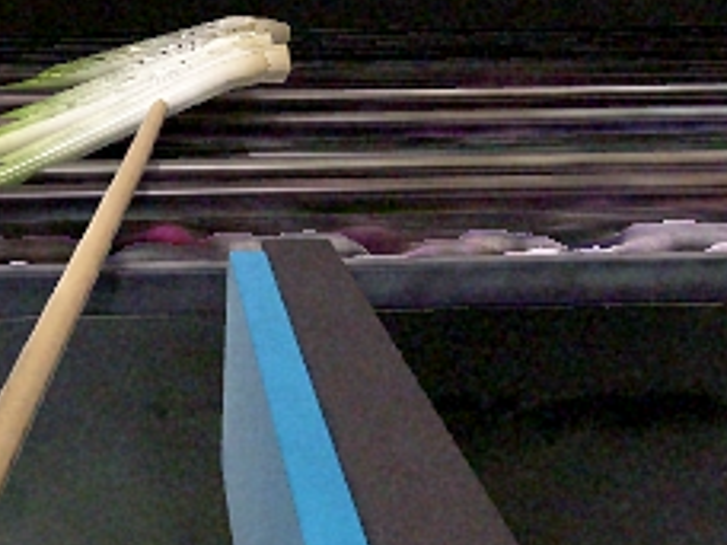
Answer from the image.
Q1. Depth to pixel (256, 74), please. In cm, please.
A1. 20.7 cm

Q2. In terms of depth, which comes first from the camera: pixel (132, 256) or pixel (154, 4)?
A2. pixel (132, 256)

Q3. What's the distance from my viewpoint to pixel (655, 20) (cm)?
A3. 70.9 cm

